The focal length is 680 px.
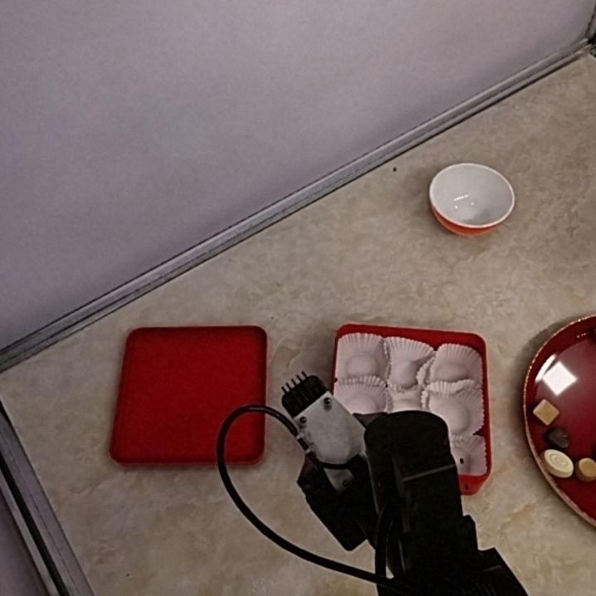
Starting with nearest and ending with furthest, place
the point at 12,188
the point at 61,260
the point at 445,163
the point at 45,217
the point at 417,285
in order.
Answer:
the point at 12,188, the point at 45,217, the point at 61,260, the point at 417,285, the point at 445,163

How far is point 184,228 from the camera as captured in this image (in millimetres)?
988

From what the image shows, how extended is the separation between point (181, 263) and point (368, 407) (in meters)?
0.359

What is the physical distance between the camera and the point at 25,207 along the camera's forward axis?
0.793 meters

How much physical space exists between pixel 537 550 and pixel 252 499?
32.2 cm

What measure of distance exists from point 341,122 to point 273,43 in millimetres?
217

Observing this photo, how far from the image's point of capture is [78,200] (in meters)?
0.833

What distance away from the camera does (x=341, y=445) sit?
54.0 cm

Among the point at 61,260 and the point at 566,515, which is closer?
the point at 566,515

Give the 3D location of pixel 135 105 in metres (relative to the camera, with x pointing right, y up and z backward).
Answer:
(-0.186, 0.221, -0.781)

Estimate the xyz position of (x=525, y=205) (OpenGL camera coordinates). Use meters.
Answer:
(0.339, 0.138, -1.019)

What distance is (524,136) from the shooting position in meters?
1.095

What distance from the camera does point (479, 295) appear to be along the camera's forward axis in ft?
3.071

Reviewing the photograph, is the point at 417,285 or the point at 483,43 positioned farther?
the point at 483,43

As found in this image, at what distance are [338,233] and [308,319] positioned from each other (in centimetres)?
15.2

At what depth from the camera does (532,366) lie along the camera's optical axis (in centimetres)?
84.5

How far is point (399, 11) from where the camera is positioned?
92.5 centimetres
